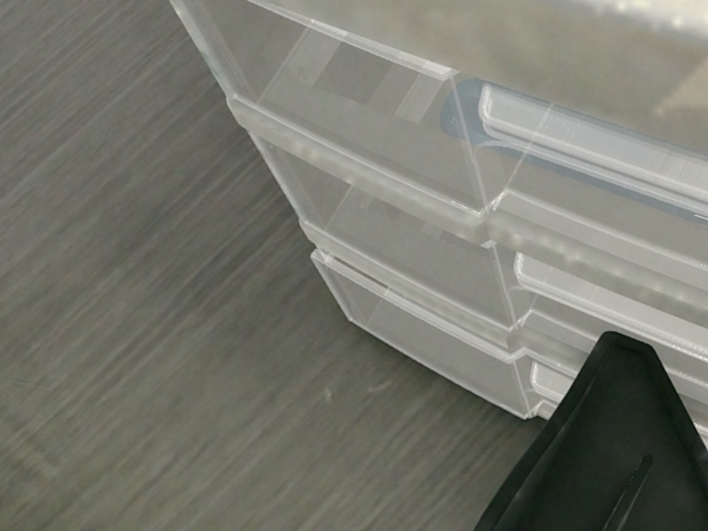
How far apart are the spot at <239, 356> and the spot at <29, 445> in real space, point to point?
The distance separating the spot at <239, 356> and the spot at <29, 445> is roughly 3.3 in.
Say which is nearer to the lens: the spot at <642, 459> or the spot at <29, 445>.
Between the spot at <29, 445> and the spot at <642, 459>, the nearer to the camera turns out to be the spot at <642, 459>.
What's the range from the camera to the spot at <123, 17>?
The spot at <123, 17> has a depth from the camera of 18.9 in.
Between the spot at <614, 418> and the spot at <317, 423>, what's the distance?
Taking depth into account, the spot at <614, 418> and the spot at <317, 423> are 5.8 in apart.
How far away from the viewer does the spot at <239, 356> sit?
The distance between the lens and the spot at <239, 356> is 15.4 in.
